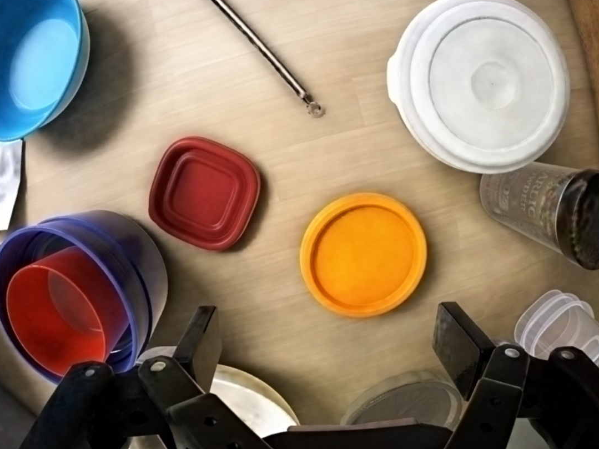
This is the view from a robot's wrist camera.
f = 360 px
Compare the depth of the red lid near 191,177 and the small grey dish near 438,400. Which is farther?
The small grey dish
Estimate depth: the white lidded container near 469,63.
13.8 centimeters
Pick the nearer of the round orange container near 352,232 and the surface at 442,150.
The surface at 442,150
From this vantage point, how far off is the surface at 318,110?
21.4 centimeters
